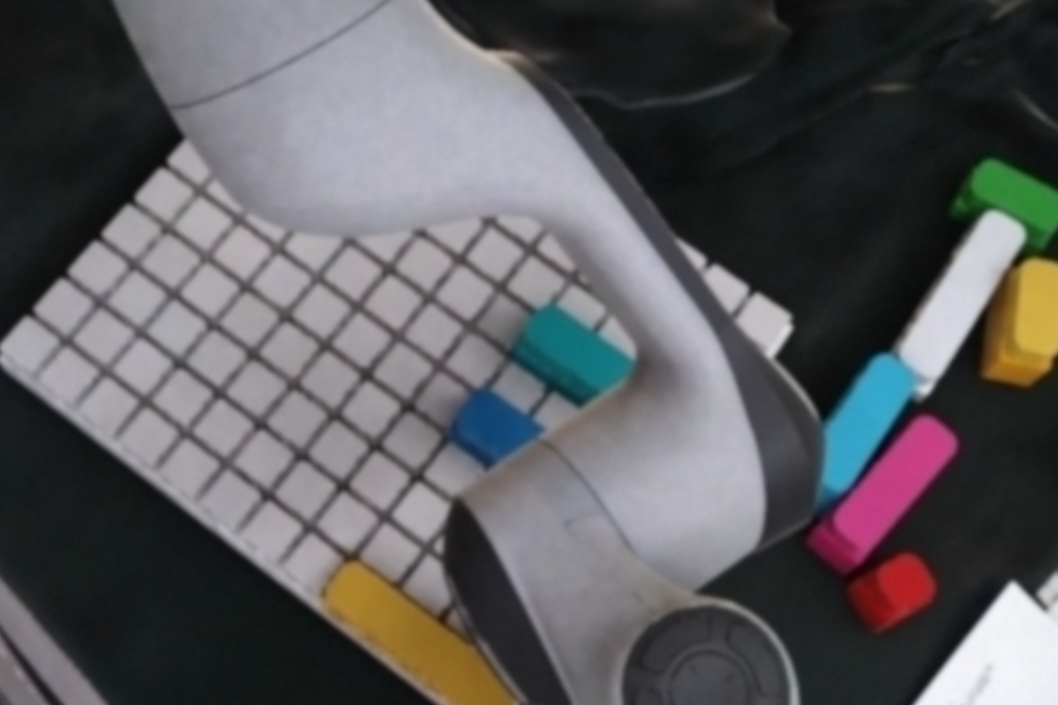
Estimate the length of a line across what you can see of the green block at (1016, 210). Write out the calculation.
Physical size ≈ 6.6 cm
Edge pixels: (962, 184), (1054, 229)
Size in the image = √((1054 − 962)² + (229 − 184)²) = 102 px
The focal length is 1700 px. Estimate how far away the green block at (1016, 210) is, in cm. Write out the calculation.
Depth = focal length × physical size / size in the image = 1700 × 6.6 / 102 = 110.0 cm
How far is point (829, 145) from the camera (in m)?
1.13
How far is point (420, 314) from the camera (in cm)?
105.7
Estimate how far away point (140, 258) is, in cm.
107.2
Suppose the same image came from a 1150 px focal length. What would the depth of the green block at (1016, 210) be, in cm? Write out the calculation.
Depth = focal length × physical size / size in the image = 1150 × 6.6 / 102 = 74.4 cm
